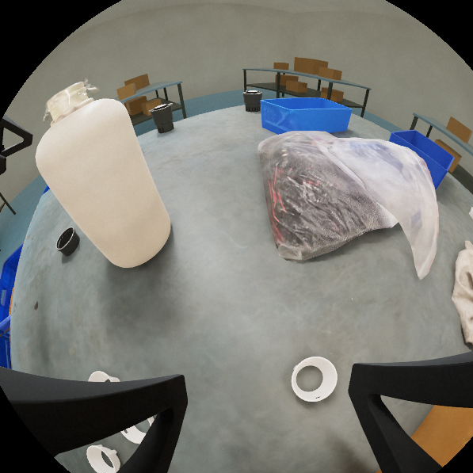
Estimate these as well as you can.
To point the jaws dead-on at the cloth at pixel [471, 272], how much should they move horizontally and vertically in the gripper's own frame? In gripper coordinates, pointing the fingers straight at the cloth at pixel [471, 272] calls for a shift of 325 mm to the right and 31 mm up.
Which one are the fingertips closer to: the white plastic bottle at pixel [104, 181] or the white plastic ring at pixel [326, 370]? The white plastic ring.
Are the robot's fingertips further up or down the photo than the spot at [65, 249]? The robot's fingertips are further down in the photo.
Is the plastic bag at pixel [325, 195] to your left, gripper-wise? no
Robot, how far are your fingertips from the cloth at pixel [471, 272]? Something like 342 mm.
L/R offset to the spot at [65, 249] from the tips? For the spot at [65, 249]: 302 mm to the left.
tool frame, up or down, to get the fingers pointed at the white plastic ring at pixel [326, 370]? In gripper coordinates, the vertical direction toward the white plastic ring at pixel [326, 370] is down.
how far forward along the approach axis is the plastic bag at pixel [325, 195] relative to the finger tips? That'd be 136 mm.
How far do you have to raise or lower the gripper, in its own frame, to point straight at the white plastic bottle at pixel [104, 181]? The up/down offset of the white plastic bottle at pixel [104, 181] from the tool axis, in gripper coordinates, is 113 mm up.
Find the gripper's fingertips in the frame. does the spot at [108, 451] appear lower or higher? The spot at [108, 451] is lower in the frame.
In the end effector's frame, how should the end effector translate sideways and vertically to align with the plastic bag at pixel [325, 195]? Aligning the claw with the plastic bag at pixel [325, 195] in the tool frame takes 75 mm to the right and 128 mm up.
